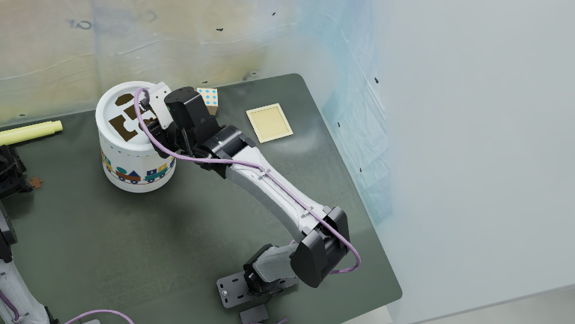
which nearer the point at (x=128, y=136) or the point at (x=284, y=263)	The point at (x=284, y=263).
camera range to the white shape sorter at (x=142, y=145)	97 cm.
the puzzle board at (x=271, y=115) depth (from camera)	136 cm.
closer one (the point at (x=335, y=244), the point at (x=152, y=169))	The point at (x=335, y=244).
estimated 3D distance, the yellow toy microphone at (x=13, y=136) to the puzzle board at (x=271, y=115)	67 cm.
the white shape sorter at (x=142, y=145)–the point at (x=152, y=169) distance	11 cm.
measured depth of the yellow toy microphone at (x=13, y=136)	110 cm.
distance camera to the point at (x=287, y=199)	74 cm.
